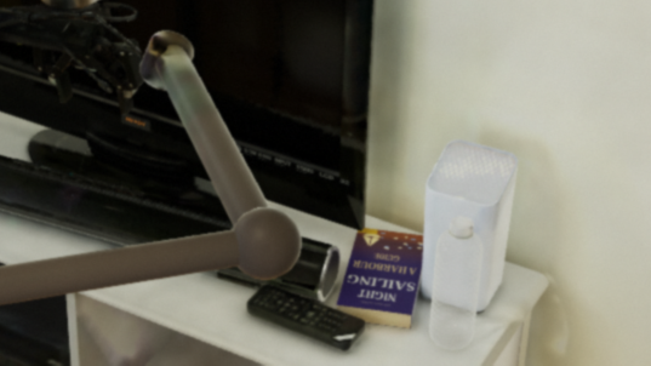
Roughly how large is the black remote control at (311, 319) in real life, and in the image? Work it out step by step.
Physical size ≈ 16.4 cm
Edges: (250, 297), (359, 337)
Apparent size = sqrt((359 - 250)^2 + (337 - 297)^2) = 116 px
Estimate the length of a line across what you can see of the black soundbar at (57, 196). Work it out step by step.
Physical size ≈ 7.8 cm
Edges: (51, 223), (64, 172)
Apparent size = sqrt((64 - 51)^2 + (223 - 172)^2) = 53 px
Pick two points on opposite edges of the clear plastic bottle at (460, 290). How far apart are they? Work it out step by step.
Physical size ≈ 6.0 cm
Edges: (432, 287), (478, 292)
Apparent size = sqrt((478 - 432)^2 + (292 - 287)^2) = 46 px
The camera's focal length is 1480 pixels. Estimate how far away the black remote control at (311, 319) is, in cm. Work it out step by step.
Depth = focal length * physical size / apparent size = 1480 * 16.4 / 116 = 209.2 cm
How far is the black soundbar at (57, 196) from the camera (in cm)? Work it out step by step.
Depth = focal length * physical size / apparent size = 1480 * 7.8 / 53 = 217.8 cm
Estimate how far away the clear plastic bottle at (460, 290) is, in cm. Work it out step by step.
Depth = focal length * physical size / apparent size = 1480 * 6.0 / 46 = 193.0 cm
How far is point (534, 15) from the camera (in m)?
1.98
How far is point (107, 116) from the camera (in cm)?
227.4
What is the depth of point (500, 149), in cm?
202.6
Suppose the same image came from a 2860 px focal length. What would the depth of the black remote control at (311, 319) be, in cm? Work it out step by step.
Depth = focal length * physical size / apparent size = 2860 * 16.4 / 116 = 404.3 cm
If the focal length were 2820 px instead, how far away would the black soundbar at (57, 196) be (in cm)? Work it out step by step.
Depth = focal length * physical size / apparent size = 2820 * 7.8 / 53 = 415.0 cm
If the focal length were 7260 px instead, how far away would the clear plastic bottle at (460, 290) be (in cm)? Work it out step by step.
Depth = focal length * physical size / apparent size = 7260 * 6.0 / 46 = 947.0 cm
